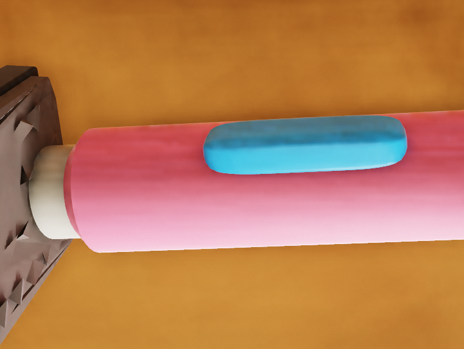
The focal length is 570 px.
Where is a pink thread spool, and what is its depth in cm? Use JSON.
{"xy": [220, 160], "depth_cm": 6.6}
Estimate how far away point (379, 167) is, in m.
0.066
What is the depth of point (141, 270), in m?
0.107
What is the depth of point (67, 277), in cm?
10.9
